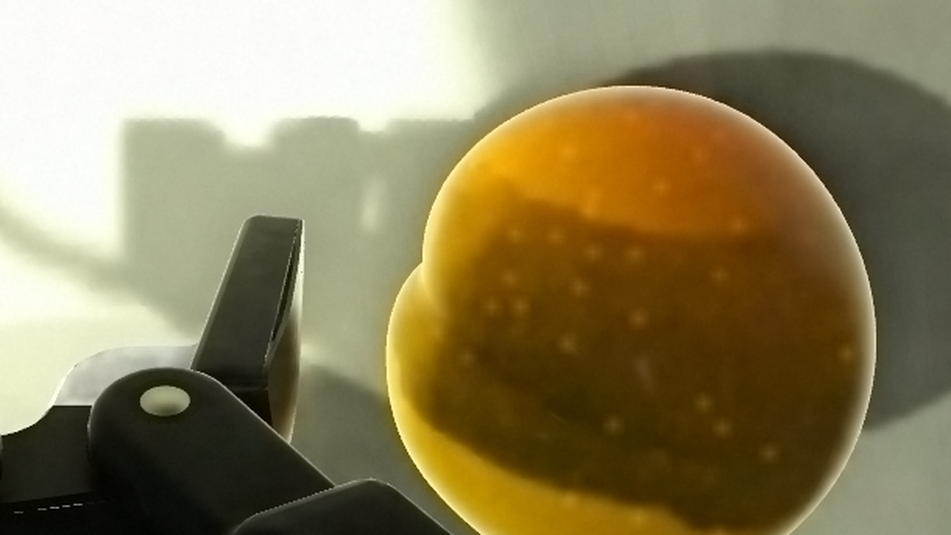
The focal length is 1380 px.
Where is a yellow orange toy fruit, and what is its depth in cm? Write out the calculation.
Location: (707, 301)
Edges: (422, 256), (861, 427)
Apparent size = sqrt((861 - 422)^2 + (427 - 256)^2) = 471 px
Real size: about 5.3 cm
Depth = focal length * real size / apparent size = 1380 * 5.3 / 471 = 15.5 cm
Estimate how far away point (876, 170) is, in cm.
19.2
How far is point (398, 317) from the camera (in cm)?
17.2
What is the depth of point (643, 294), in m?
0.146
